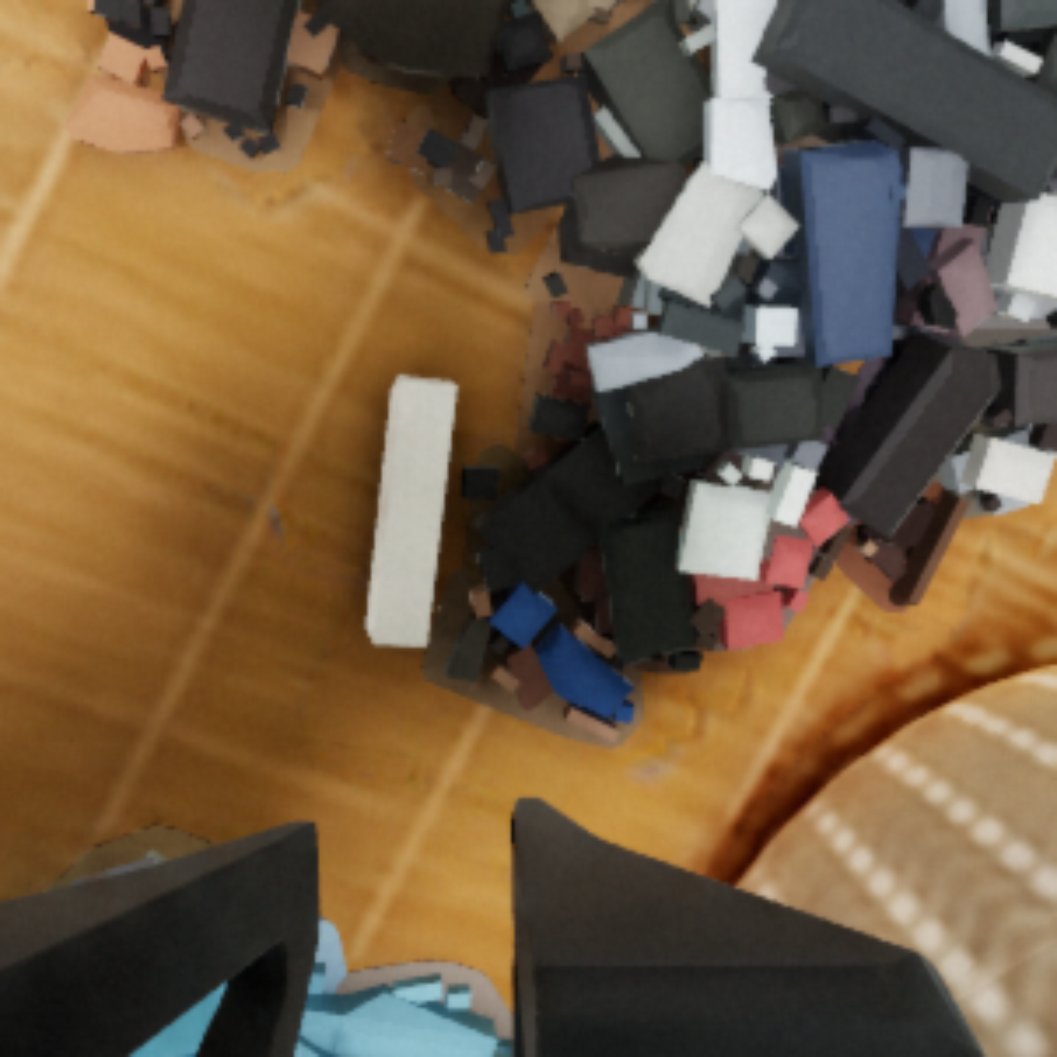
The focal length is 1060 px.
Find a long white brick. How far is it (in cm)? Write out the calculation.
Position in the image: (411, 453)
Edge pixels: (395, 643), (425, 378)
Size in pixels = √((425 − 395)² + (643 − 378)²) = 267 px
Physical size ≈ 4.9 cm
Depth = focal length × physical size ÷ size in pixels = 1060 × 4.9 ÷ 267 = 19.5 cm
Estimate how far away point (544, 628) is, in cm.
20.8
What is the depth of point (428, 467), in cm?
19.0
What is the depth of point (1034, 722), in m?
0.192
